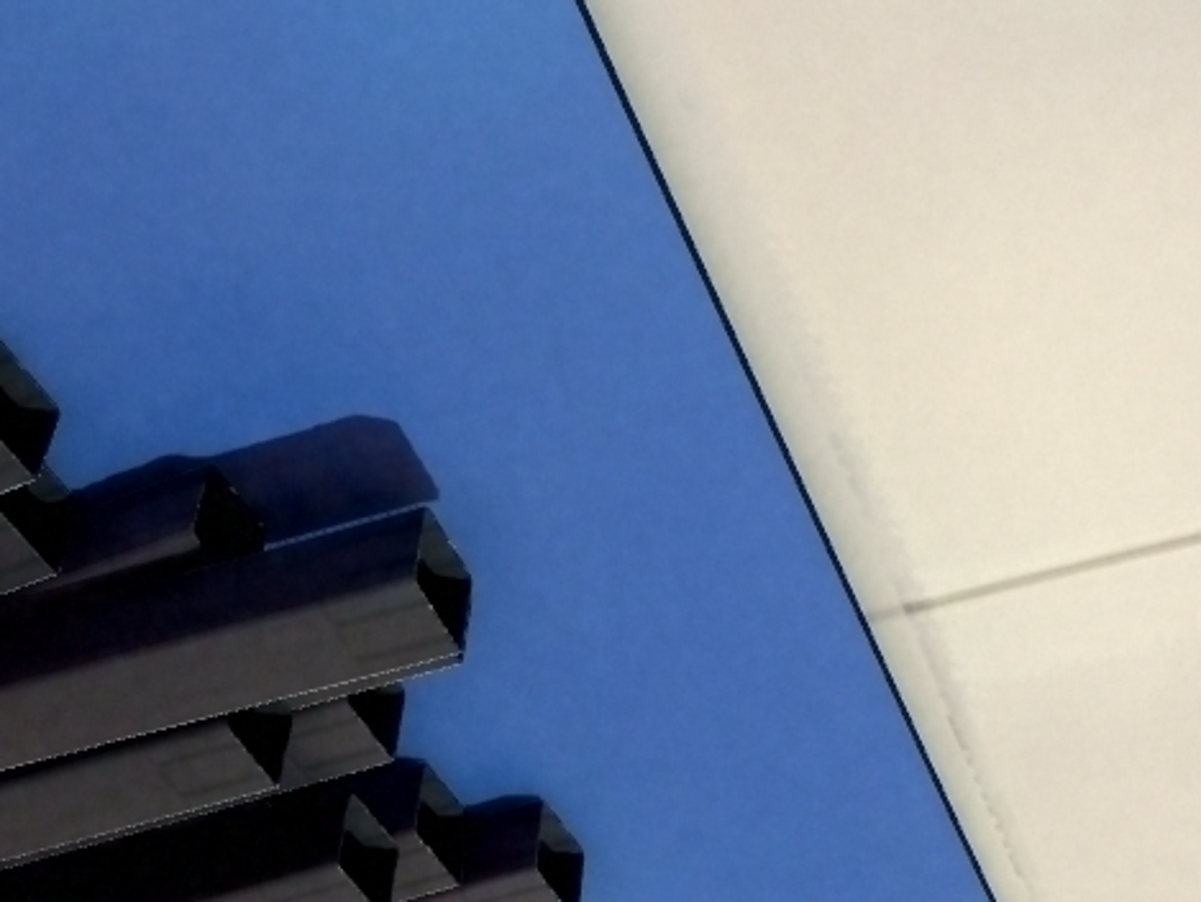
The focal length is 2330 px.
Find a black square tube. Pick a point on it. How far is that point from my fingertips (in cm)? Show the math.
Where the fingertips would meet: pixel (484, 852), depth ≈ 9.5 cm
Black square tube: pixel (144, 652), depth ≈ 43.6 cm
Forward = object depth - fingertip depth = 43.6 - 9.5 = 34.1 cm
Right of the fingertips ≈ -8.8 cm
Down from the fingertips ≈ -0.4 cm
Total distance = √(forward² + right² + down²) = √(34.1² + (-8.8)² + (-0.4)²) = 35.2 cm
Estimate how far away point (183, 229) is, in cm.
41.9
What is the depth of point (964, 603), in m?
0.484
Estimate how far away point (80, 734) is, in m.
0.453
